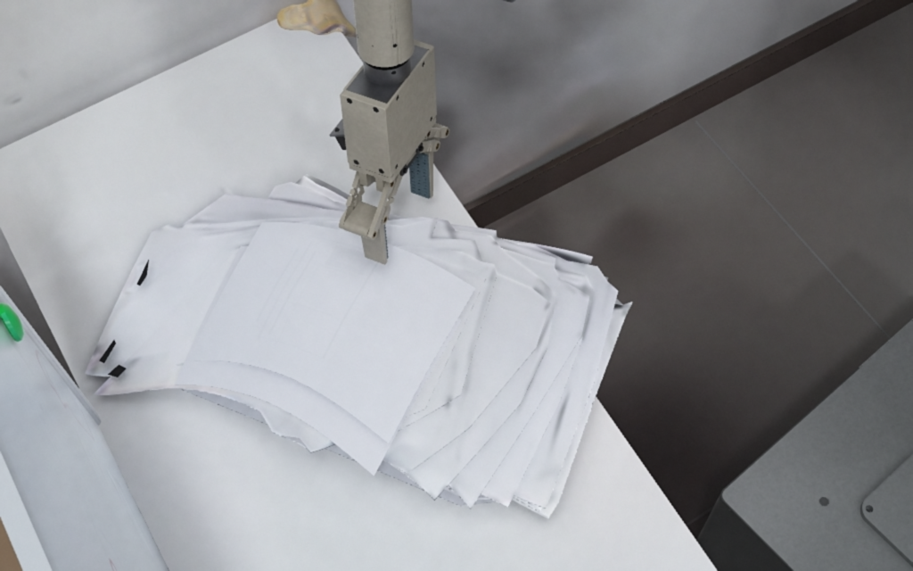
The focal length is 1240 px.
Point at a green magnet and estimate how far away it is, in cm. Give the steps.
Pixel: (18, 332)
Opposite edges: (2, 302), (21, 340)
Apparent size = √((21 - 2)² + (340 - 302)²) = 42 px
Actual size ≈ 2.9 cm
Distance = focal length × actual size / apparent size = 1240 × 2.9 / 42 = 85.6 cm
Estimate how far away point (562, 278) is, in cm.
111.9
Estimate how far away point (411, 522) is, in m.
1.073
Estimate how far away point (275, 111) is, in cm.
127.8
